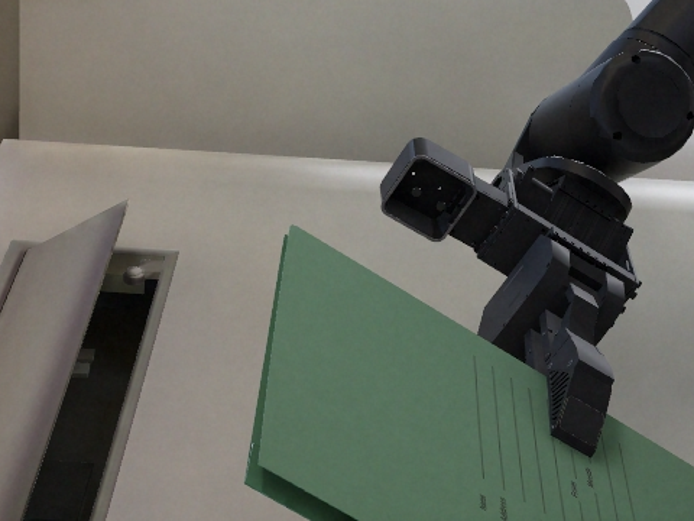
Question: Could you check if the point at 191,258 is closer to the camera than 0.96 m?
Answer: no

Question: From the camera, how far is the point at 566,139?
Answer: From the viewpoint of this photo, the point at 566,139 is 1.4 m away.

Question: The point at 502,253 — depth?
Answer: From the viewpoint of this photo, the point at 502,253 is 1.3 m away.

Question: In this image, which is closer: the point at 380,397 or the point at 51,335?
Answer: Depth-wise, of the point at 380,397 and the point at 51,335, the nearer is the point at 380,397.

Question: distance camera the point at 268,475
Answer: The point at 268,475 lies at roughly 0.9 m from the camera.

